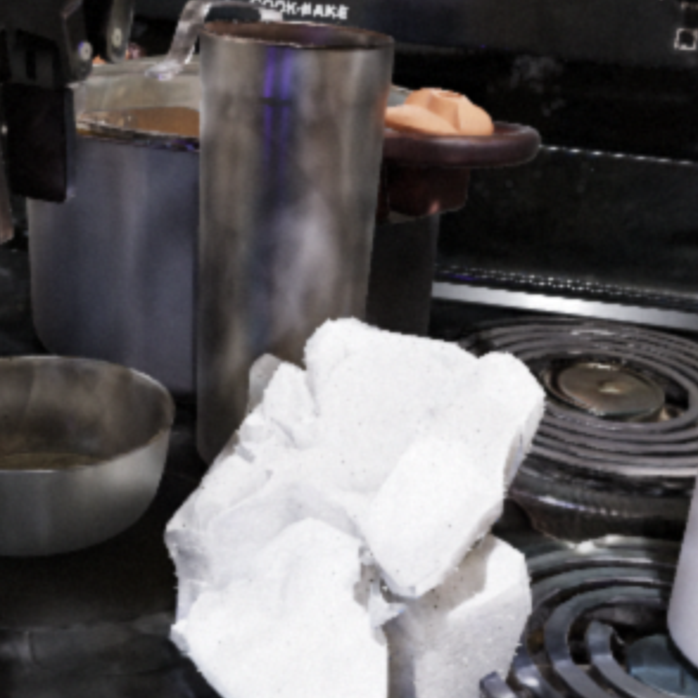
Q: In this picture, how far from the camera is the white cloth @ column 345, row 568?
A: 0.351 meters
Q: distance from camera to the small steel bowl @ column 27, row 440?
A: 0.515 meters
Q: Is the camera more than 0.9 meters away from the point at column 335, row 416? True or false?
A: False
